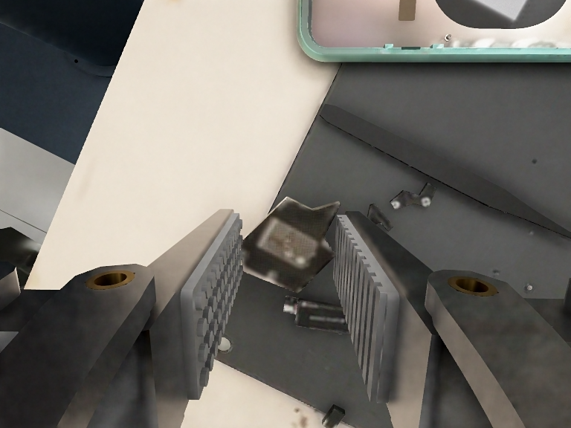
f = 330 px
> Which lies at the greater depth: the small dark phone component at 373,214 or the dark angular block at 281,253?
small dark phone component
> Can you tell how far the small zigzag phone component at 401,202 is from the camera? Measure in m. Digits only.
0.141
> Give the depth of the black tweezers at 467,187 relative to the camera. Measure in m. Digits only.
0.135
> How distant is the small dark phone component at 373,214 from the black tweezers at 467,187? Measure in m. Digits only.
0.038
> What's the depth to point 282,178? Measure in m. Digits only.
0.147
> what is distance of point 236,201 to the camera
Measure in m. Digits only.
0.149
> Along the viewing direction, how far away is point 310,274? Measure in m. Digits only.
0.108
